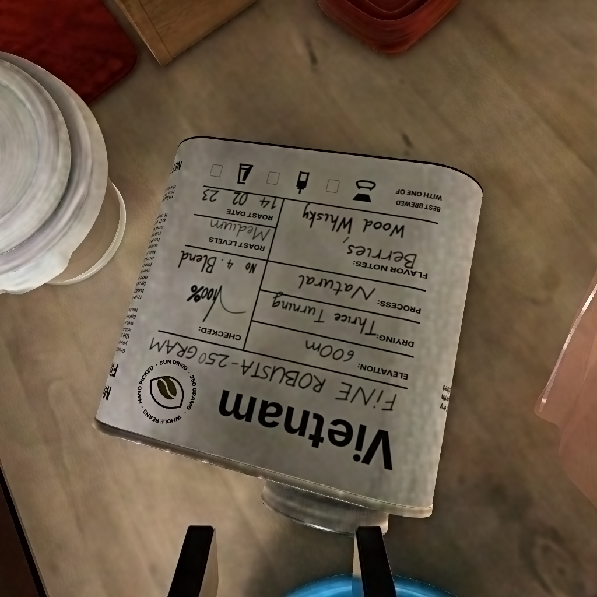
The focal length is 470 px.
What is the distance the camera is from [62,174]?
0.167 m

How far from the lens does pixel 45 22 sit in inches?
10.72

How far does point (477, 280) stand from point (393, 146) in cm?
7.4

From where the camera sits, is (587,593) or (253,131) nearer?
(587,593)

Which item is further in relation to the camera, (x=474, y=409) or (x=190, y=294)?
(x=474, y=409)

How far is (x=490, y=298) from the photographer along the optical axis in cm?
19.5

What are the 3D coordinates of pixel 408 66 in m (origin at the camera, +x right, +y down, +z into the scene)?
(0.053, -0.113, 0.228)

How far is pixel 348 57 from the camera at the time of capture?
0.235 meters

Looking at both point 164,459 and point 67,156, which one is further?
point 164,459

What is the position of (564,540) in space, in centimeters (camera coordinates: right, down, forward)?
(9.7, 8.8, 17.1)

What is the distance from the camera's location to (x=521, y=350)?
0.188m

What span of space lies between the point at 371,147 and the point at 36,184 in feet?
0.465

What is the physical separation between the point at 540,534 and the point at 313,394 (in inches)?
4.25

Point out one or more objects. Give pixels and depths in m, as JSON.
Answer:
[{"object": "coffee tin", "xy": [244, 323], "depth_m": 0.148}]

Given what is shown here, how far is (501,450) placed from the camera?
0.181 meters

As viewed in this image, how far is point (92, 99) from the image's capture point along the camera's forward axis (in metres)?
0.254

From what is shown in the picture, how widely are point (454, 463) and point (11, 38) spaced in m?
0.328

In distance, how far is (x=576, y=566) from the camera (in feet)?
0.552
